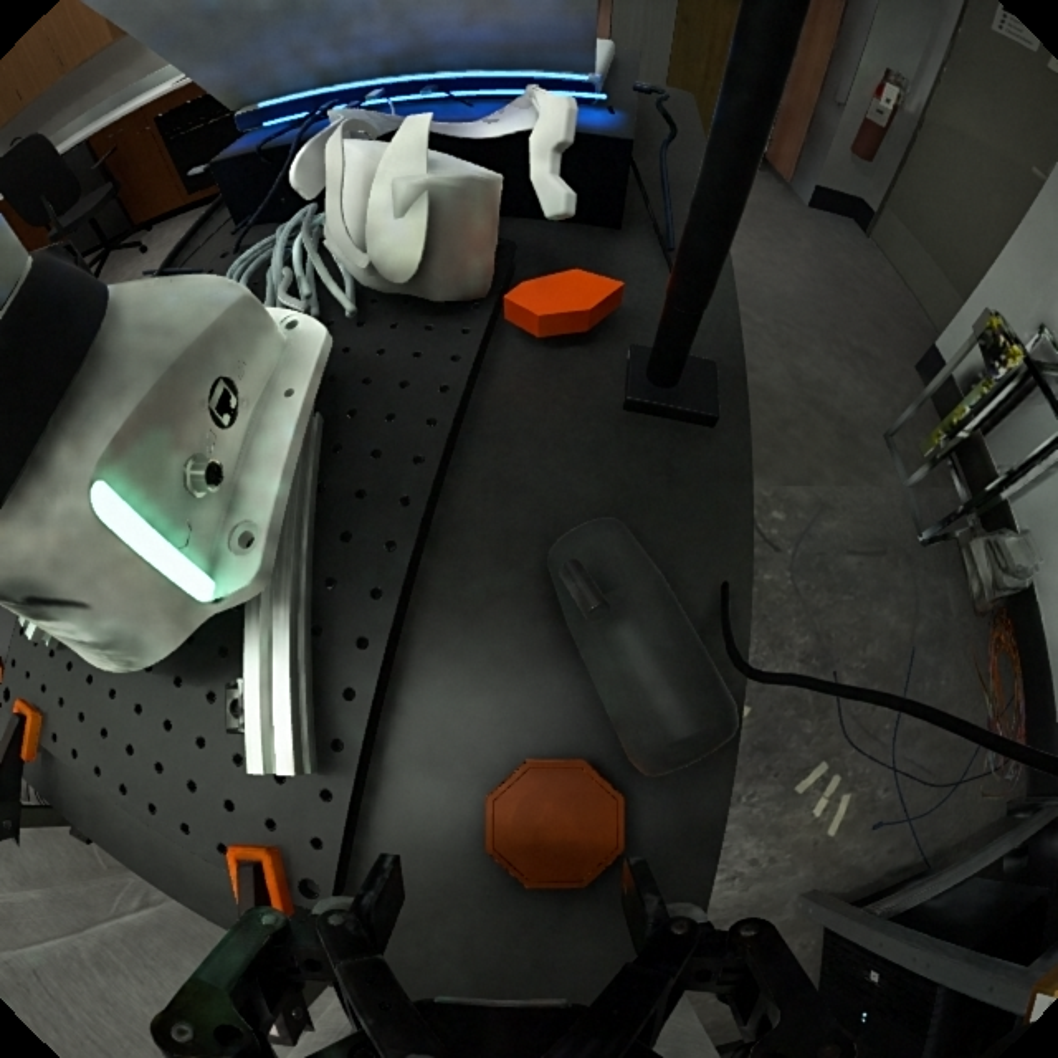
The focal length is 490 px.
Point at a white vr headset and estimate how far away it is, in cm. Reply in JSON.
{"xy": [433, 199], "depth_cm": 22.8}
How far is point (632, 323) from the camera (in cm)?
32.2
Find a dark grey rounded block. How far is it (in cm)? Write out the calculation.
Pixel: (607, 595)
Edge pixels: (587, 668), (687, 618)
Span in pixels = √((687 - 587)² + (668 - 618)²) = 112 px
True span ≈ 4.8 cm
Distance = focal length · true span / span in pixels = 490 · 4.8 / 112 = 21.0 cm
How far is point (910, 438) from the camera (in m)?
1.314
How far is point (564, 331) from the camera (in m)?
0.296
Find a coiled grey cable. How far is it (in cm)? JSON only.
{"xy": [265, 250], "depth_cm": 34.0}
